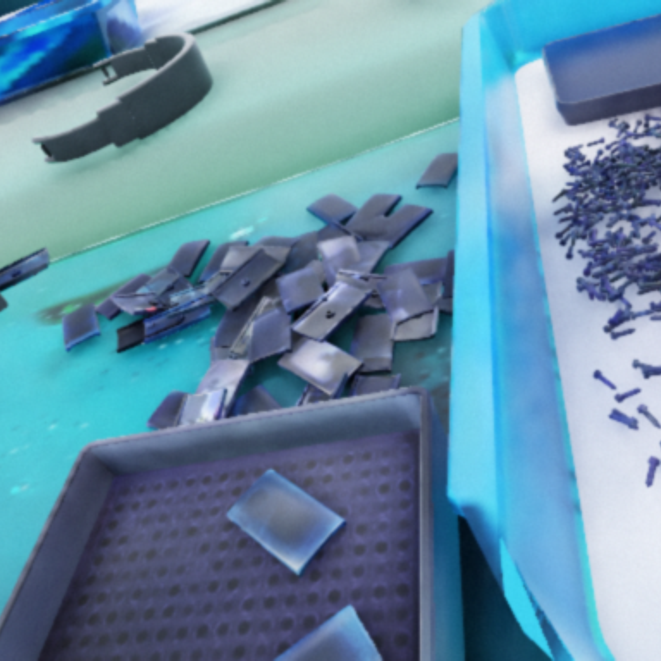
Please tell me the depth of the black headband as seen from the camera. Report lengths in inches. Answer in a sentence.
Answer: The depth of the black headband is 18 inches.
